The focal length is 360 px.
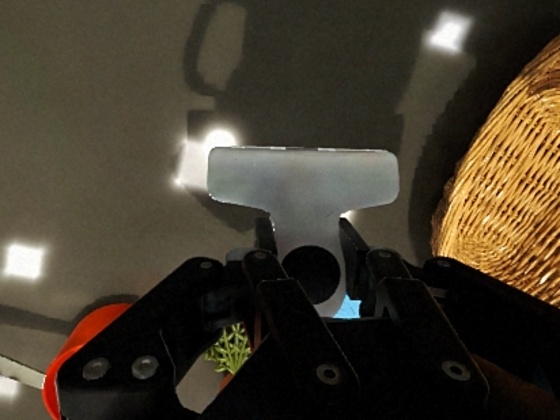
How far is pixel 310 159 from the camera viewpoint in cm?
15.8

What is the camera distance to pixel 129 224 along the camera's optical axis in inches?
10.17

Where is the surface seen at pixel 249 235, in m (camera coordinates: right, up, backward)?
(-0.025, -0.017, -0.274)

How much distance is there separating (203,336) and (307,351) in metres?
0.052

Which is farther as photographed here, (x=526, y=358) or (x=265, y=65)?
(x=265, y=65)

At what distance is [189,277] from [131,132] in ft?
0.542

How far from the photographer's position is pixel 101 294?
275 millimetres

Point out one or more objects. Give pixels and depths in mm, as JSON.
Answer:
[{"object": "white clip", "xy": [370, 178], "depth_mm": 161}]

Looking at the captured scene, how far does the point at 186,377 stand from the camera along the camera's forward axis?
313 millimetres

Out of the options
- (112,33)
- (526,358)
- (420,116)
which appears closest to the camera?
(526,358)

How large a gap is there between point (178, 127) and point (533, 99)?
0.818 ft

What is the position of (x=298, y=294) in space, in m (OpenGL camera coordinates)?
(0.004, -0.021, -0.097)

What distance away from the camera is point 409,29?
23.6 centimetres

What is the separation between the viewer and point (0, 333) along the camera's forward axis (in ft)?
0.905

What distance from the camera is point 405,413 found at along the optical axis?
7.3cm

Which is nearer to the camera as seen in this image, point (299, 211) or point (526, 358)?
point (526, 358)

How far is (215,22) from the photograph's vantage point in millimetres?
218

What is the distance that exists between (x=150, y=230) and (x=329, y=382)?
0.220m
